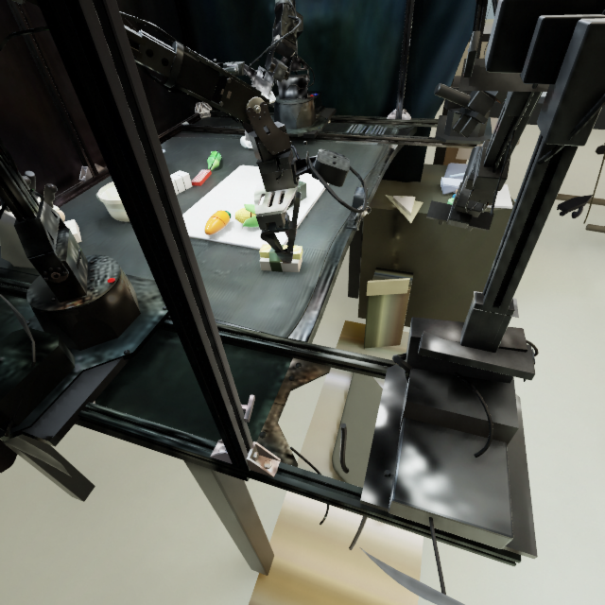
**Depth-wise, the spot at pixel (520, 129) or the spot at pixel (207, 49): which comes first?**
That would be the spot at pixel (520, 129).

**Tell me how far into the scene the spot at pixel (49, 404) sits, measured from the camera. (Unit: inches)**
18.2 inches, roughly.

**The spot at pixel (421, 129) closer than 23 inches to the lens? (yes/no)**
no

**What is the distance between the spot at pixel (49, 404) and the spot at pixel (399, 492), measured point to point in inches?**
I'd say 16.8 inches.

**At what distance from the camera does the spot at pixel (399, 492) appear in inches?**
That's 13.2 inches.

